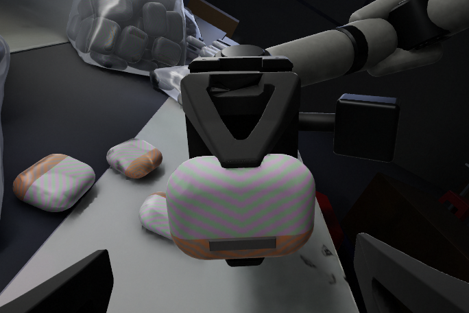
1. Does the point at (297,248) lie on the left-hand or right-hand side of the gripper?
right
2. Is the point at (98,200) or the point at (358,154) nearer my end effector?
the point at (358,154)
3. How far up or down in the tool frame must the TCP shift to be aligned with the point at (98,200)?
82 millimeters down
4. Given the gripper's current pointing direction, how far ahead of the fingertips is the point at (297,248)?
about 21 millimeters
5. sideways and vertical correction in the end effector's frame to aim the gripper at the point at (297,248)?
25 millimeters right, 16 millimeters down
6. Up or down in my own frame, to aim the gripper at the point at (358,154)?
down
